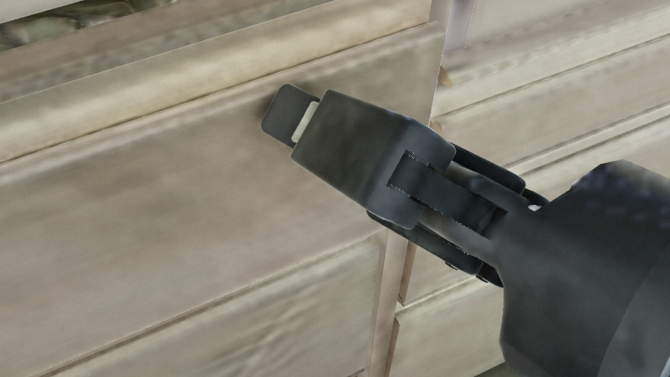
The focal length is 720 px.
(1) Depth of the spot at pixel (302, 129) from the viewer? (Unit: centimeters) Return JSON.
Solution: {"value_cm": 25.7}
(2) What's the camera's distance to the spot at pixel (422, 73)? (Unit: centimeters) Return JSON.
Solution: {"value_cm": 32.3}
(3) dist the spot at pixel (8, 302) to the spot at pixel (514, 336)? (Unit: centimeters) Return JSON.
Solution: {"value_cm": 22.0}
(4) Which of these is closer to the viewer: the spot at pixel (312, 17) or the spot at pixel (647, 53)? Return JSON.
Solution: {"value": "spot at pixel (312, 17)"}
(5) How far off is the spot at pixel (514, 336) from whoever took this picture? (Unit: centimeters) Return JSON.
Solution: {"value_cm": 20.3}
